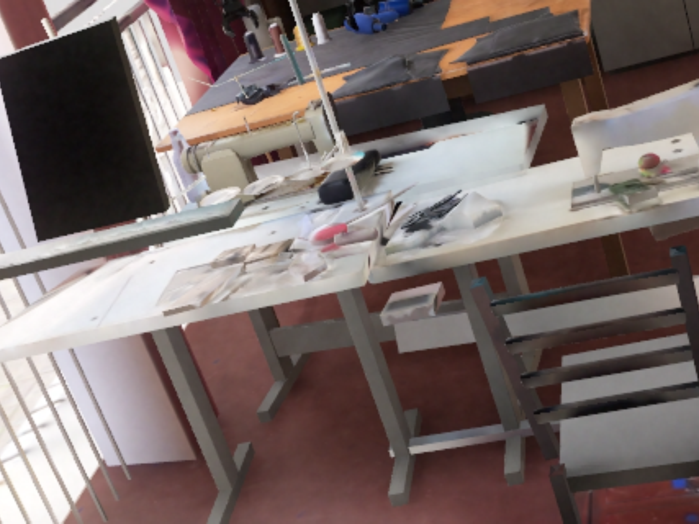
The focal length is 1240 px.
Estimate, in the real 3D scene, the distance from the crumpled whitish material at (x=426, y=228) to pixel (x=634, y=177).
a: 114 cm
b: 55 cm
Answer: b: 55 cm
I want to know how far the crumpled whitish material at (x=426, y=228) is from the camera.
a: 325 cm
b: 70 cm
c: 151 cm
d: 32 cm
Answer: a: 325 cm
Distance between pixel (x=501, y=397) and pixel (x=298, y=331) please
a: 94 cm
b: 183 cm
Answer: a: 94 cm
Is the distance from the camera to pixel (x=501, y=397) smaller than the distance from the camera to pixel (x=344, y=323)?
a: No
b: Yes
Answer: b: Yes
Distance between pixel (x=259, y=31) and pixel (x=593, y=15) please
a: 173 cm
b: 314 cm
Answer: a: 173 cm
Looking from the camera, how much further away is pixel (x=593, y=15) than pixel (x=634, y=177)?
a: 1028 cm
b: 556 cm
c: 1900 cm
d: 300 cm
Answer: d: 300 cm
Compare the depth of pixel (x=298, y=331) and pixel (x=259, y=31). Which is farther?
a: pixel (x=259, y=31)
b: pixel (x=298, y=331)
Answer: a: pixel (x=259, y=31)
What distance is pixel (x=414, y=10) from the camera at?
a: 843 cm
b: 1452 cm
c: 284 cm
d: 490 cm
Answer: d: 490 cm
